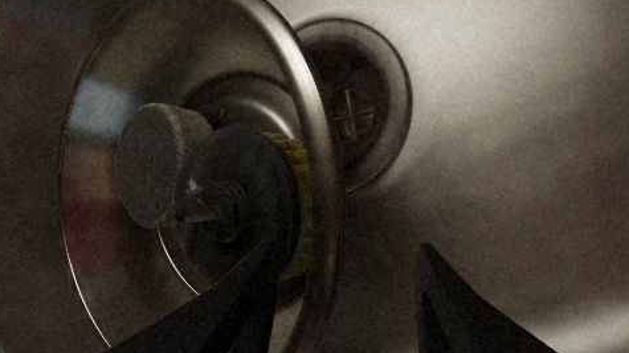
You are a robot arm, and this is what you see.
- to get to the point at 405,299, which way does the gripper go and how far on each axis
(in cm) No need to be exact. Leave out the unit. Count right and up and forward as positive.
= [+3, -8, +4]
- to get to the point at 318,120, which way does the gripper go and how far on each axis
(in cm) No need to be exact. Leave out the unit. Use signs: + is right and up and forward.
= [-1, +3, +3]
- Is the grey round sponge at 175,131 leftward or rightward of the gripper?
= left
- How far should the end effector advance along its axis to be level with the grey round sponge, in cm? No need to be exact. Leave out the unit.
= 10
